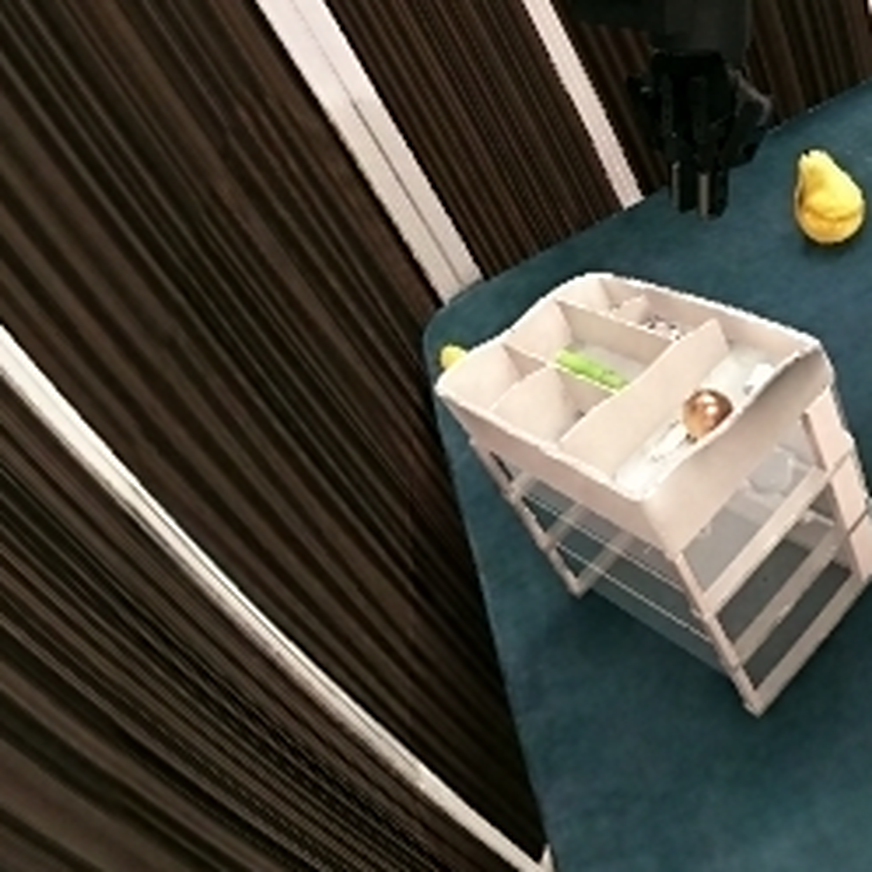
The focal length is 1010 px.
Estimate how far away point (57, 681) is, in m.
0.500
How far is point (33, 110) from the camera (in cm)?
76.7
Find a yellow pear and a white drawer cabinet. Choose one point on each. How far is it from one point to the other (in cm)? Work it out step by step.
Yellow pear: at (821, 180), depth: about 94.1 cm
White drawer cabinet: at (702, 562), depth: about 56.8 cm
Gap across the image: about 35.2 cm
Depth gap = 94.1 - 56.8 = 37.3 cm
Distance = sqrt(gap across the image^2 + depth gap^2) = sqrt(35.2^2 + 37.3^2) = 51.3 cm
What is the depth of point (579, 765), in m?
0.676
